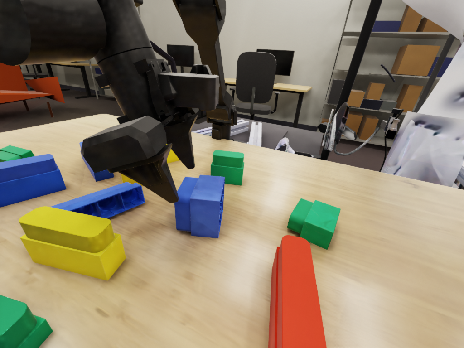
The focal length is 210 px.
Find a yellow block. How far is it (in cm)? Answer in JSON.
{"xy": [75, 231], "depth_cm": 20.4}
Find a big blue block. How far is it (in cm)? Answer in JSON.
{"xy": [23, 185], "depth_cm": 32.3}
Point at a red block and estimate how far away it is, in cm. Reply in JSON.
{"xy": [307, 331], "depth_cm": 14.1}
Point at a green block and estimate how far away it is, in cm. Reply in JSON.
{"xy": [314, 225], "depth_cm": 27.8}
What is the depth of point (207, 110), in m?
0.215
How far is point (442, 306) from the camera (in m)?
0.224
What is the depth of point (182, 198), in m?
0.264
